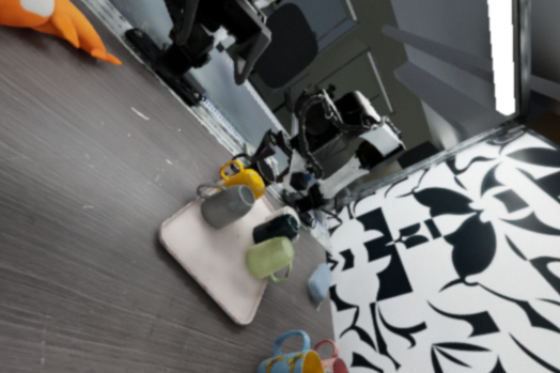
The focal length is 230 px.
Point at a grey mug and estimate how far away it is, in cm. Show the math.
Location: (222, 214)
Edges: (200, 206), (253, 206)
Span in the image = 253 - 200 = 53 px
Real span ≈ 11.9 cm
Distance = focal length * real span / span in the image = 230 * 11.9 / 53 = 51.6 cm
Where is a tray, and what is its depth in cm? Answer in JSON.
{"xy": [183, 230], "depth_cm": 45.3}
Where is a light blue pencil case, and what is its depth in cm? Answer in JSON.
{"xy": [323, 274], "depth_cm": 83.4}
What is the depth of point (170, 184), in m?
0.480
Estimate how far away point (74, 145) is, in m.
0.356
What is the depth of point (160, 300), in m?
0.368
